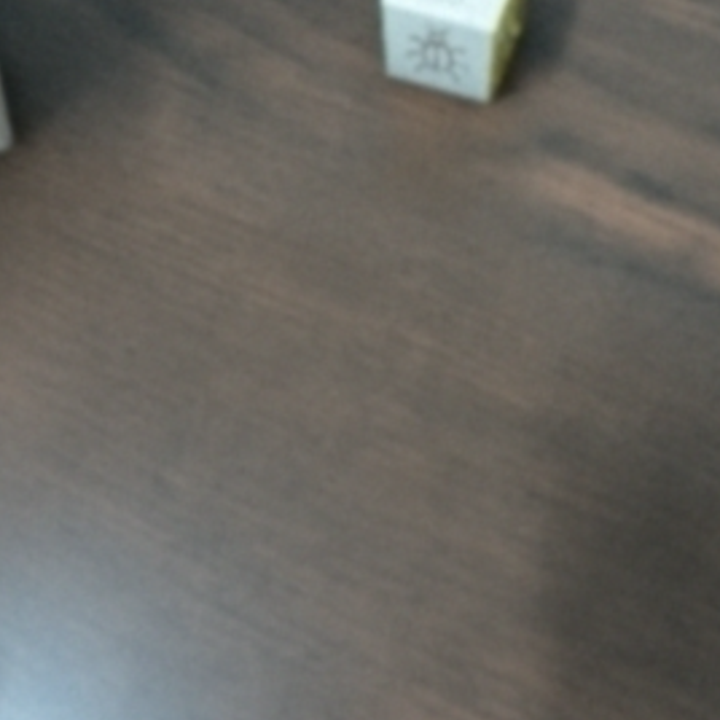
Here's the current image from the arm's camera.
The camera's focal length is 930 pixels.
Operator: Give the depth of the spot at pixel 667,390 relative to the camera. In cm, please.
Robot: 21.5 cm
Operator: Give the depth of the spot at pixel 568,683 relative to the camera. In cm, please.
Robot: 19.4 cm
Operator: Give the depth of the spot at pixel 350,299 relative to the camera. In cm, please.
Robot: 23.0 cm
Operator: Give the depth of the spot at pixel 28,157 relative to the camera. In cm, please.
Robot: 25.3 cm
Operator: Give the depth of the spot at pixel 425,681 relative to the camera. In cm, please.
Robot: 19.7 cm
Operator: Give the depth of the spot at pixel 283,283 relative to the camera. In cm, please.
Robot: 23.3 cm
